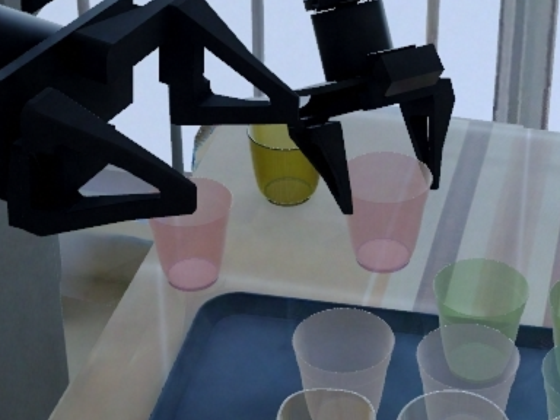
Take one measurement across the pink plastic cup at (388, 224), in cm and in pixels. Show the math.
Real size ~ 9.5 cm
Endpoints: (387, 272), (390, 151)
Size in pixels = sqrt((390 - 387)**2 + (272 - 151)**2) = 121 px
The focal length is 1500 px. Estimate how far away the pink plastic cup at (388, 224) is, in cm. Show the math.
Depth = focal length * real size / size in pixels = 1500 * 9.5 / 121 = 117.8 cm
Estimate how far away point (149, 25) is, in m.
0.71
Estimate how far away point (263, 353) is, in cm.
118.2
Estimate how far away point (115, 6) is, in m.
0.72
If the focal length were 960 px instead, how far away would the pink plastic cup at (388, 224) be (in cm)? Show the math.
Depth = focal length * real size / size in pixels = 960 * 9.5 / 121 = 75.4 cm
